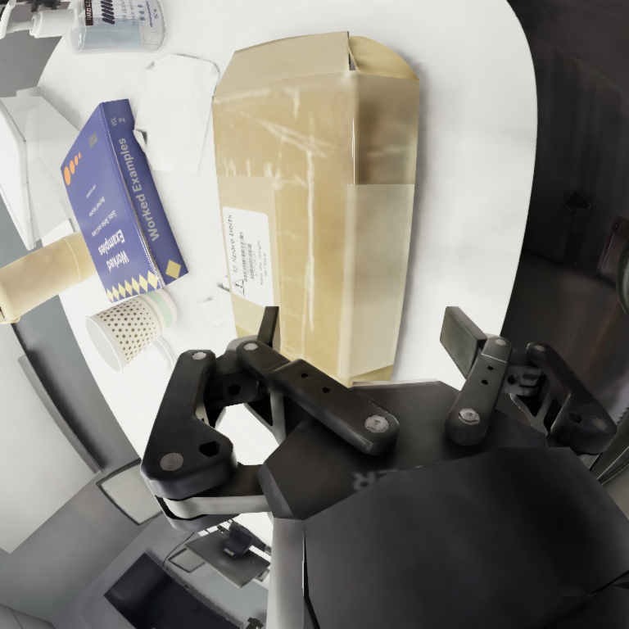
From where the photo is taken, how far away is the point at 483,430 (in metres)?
0.070

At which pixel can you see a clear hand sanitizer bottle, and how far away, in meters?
[119,23], 0.168 meters

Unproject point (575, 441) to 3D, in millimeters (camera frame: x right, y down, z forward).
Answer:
(80, 39, 70)

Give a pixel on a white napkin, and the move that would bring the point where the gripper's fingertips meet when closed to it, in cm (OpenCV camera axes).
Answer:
(177,89), offset (-16.3, -22.5, 7.4)

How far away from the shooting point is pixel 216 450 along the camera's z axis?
0.075m

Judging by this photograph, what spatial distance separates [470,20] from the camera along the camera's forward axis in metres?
0.123

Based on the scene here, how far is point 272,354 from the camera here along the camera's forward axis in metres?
0.109

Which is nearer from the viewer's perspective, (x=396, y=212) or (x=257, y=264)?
(x=396, y=212)

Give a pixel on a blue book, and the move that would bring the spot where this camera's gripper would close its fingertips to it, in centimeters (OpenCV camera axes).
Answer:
(132, 230), offset (-23.3, -9.5, 14.4)

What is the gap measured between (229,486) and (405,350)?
0.224m

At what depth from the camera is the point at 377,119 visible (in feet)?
0.460

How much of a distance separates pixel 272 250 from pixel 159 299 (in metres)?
0.262

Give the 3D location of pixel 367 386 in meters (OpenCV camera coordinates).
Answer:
(0.017, 0.023, 0.099)

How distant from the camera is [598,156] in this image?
540mm

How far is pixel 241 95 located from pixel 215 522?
22.1cm

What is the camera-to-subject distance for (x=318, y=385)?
0.290ft

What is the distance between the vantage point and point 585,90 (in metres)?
0.471

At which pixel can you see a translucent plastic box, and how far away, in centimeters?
[51, 193], 36.8 centimeters

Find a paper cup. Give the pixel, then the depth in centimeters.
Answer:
[138,320], 36.5 centimeters

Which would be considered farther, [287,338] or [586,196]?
[586,196]

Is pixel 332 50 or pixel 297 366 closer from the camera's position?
pixel 297 366

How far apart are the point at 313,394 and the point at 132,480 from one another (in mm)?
1878
